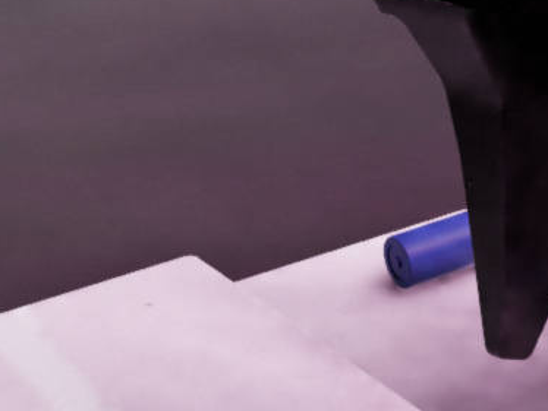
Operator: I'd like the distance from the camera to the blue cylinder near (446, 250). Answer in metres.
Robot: 0.874 m
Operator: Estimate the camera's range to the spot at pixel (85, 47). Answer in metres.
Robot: 1.100 m
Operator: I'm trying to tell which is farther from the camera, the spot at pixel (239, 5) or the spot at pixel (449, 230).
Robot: The spot at pixel (239, 5)
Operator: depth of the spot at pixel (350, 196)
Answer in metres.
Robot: 0.957 m
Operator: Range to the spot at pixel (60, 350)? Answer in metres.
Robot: 0.832 m
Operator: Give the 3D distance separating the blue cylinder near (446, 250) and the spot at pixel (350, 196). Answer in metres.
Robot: 0.088 m
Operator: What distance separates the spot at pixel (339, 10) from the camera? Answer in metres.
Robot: 1.109 m
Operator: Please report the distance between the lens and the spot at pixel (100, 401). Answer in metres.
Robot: 0.802 m
